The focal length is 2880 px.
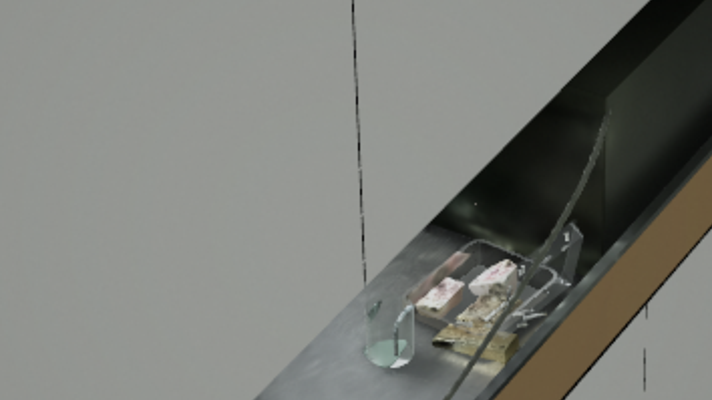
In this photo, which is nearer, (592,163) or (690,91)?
(592,163)

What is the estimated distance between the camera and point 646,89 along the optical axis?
4.222 m

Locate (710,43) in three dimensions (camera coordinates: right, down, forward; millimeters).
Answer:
(539, -238, 4384)

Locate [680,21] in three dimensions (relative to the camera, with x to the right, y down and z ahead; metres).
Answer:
(0.480, -0.264, 4.263)

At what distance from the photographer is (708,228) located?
14.758 ft

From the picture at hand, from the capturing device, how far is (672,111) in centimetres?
433.2

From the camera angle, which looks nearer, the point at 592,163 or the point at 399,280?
the point at 592,163

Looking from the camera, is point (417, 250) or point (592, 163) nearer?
point (592, 163)

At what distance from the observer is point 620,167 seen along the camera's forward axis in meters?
4.223

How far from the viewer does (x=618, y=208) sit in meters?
4.261

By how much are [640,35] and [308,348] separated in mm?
670

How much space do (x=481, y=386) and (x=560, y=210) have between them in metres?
0.311

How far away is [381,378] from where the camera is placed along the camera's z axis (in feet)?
13.624

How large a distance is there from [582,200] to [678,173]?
212 millimetres

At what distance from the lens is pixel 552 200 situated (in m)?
4.261

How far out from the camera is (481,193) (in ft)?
14.221

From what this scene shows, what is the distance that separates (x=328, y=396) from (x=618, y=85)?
0.609 metres

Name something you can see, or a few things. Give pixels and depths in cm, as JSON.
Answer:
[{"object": "packet", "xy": [451, 288], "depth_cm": 427.8}, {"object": "clear glass container", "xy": [391, 334], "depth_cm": 413.3}]
